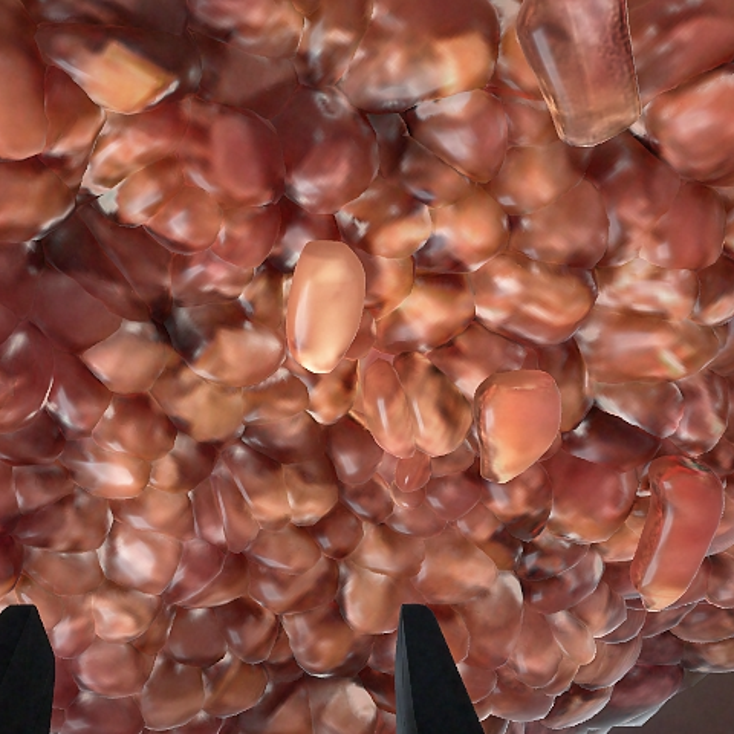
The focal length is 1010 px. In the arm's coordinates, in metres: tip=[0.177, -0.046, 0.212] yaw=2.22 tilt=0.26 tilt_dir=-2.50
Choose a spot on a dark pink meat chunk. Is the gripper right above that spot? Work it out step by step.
Dark pink meat chunk: at (551, 32)
Going straight down, the gripper lands at: (269, 195)
Error right in the picture ≈ 0.059 m
Error up in the picture ≈ 0.040 m
Picture right, in the arm's axes = (cos(yaw), sin(yaw)) = (cos(2.22), sin(2.22)) = (-0.605, 0.797)
Picture up, in the arm's axes = (-sin(yaw), cos(yaw)) = (-0.797, -0.605)
Move = error right · picture right + error up · picture up = 0.059 · (-0.605, 0.797) + 0.040 · (-0.797, -0.605) = (-0.068, 0.023) m
Goal = tip + move = (0.177, -0.046) + (-0.068, 0.023) = (0.109, -0.023) m
Distance to move = √((-0.068)² + 0.023²) = 0.072 m
Lined up (within 0.02 m)? 0.072 ≥ 0.02, so no
